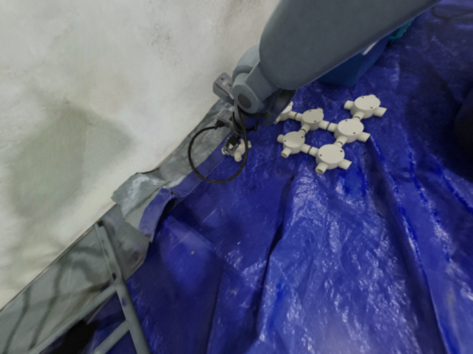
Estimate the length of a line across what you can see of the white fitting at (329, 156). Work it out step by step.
Actual size ≈ 7.2 cm
Edges: (327, 144), (332, 168)
Size in the image = √((332 − 327)² + (168 − 144)²) = 25 px
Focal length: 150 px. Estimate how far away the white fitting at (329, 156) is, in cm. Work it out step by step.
Depth = focal length × actual size ÷ size in the image = 150 × 7.2 ÷ 25 = 43.2 cm
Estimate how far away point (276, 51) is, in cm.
14.2
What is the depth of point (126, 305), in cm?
39.0
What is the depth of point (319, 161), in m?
0.43
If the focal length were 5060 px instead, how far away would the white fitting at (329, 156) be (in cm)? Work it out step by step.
Depth = focal length × actual size ÷ size in the image = 5060 × 7.2 ÷ 25 = 1457.3 cm
